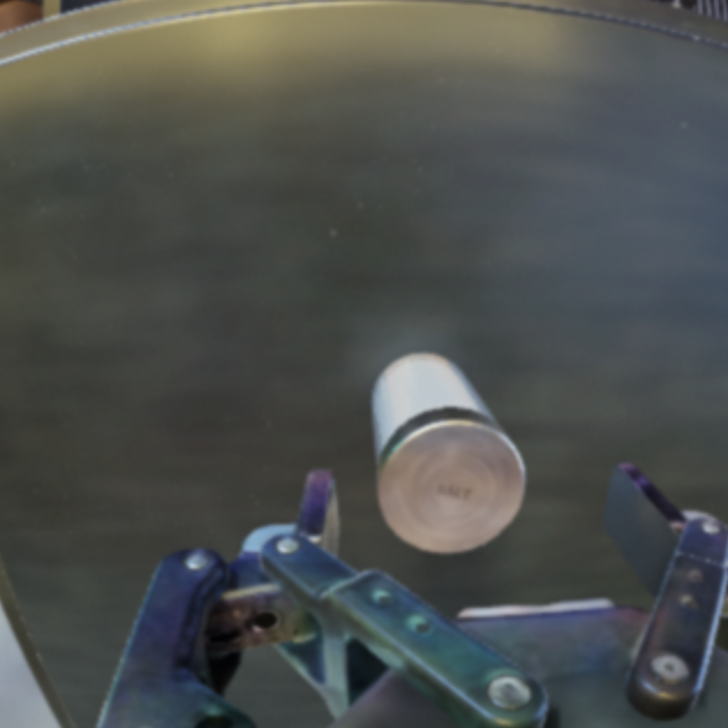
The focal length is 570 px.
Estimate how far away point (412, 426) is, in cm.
16.3
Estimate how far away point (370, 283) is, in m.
0.229
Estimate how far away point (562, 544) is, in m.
0.282
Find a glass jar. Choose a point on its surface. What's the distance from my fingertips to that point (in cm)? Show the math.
Where the fingertips would meet: pixel (472, 478), depth ≈ 17.1 cm
Glass jar: pixel (405, 398), depth ≈ 18.8 cm
Forward = object depth - fingertip depth = 18.8 - 17.1 = 1.7 cm
Right of the fingertips ≈ -1.9 cm
Down from the fingertips ≈ -2.6 cm
Total distance = sqrt(forward^2 + right^2 + down^2) = sqrt(1.7^2 + (-1.9)^2 + (-2.6)^2) = 3.6 cm
